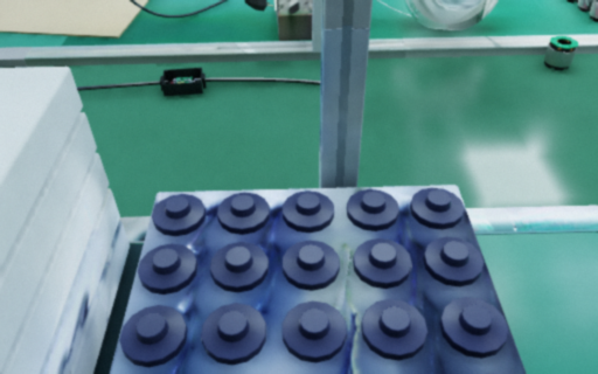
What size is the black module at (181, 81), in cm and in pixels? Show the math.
True span ≈ 7.1 cm
Edges: (160, 83), (205, 80)
Span in pixels = √((205 − 160)² + (83 − 80)²) = 45 px
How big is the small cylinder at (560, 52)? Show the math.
True span ≈ 5.9 cm
Edges: (554, 69), (566, 36)
Span in pixels = √((566 − 554)² + (69 − 36)²) = 35 px
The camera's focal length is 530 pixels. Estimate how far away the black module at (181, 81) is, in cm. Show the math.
Distance = focal length × true span / span in pixels = 530 × 7.1 / 45 = 83.6 cm
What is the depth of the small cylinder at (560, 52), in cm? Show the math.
Distance = focal length × true span / span in pixels = 530 × 5.9 / 35 = 89.3 cm
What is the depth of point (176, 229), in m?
0.480
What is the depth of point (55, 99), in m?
0.415
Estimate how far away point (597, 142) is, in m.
0.747
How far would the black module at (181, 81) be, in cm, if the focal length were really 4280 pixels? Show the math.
Distance = focal length × true span / span in pixels = 4280 × 7.1 / 45 = 675.3 cm
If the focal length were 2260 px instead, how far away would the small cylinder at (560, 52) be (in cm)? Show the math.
Distance = focal length × true span / span in pixels = 2260 × 5.9 / 35 = 381.0 cm
